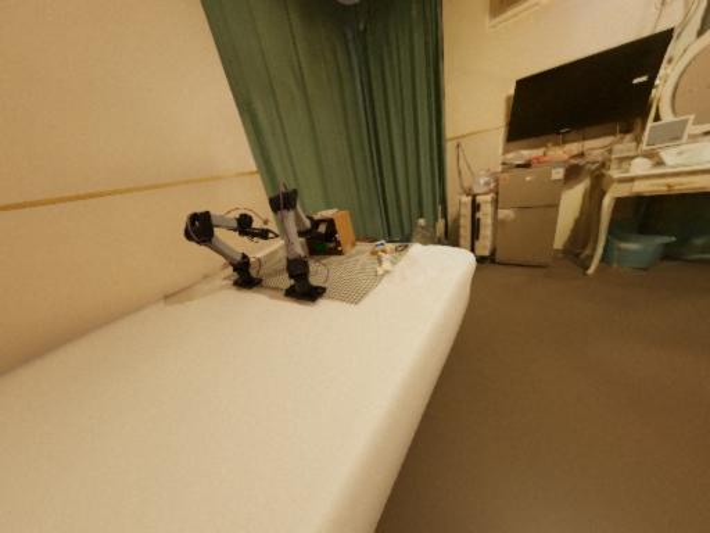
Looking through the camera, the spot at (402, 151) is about 263 centimetres away.
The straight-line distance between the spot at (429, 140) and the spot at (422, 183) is 46 centimetres.
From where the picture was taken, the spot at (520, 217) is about 180 centimetres away.
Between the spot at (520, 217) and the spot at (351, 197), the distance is 181 centimetres.
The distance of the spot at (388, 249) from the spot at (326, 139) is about 180 centimetres.
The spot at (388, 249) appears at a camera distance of 115 centimetres.
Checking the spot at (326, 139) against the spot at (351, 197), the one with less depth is the spot at (326, 139).
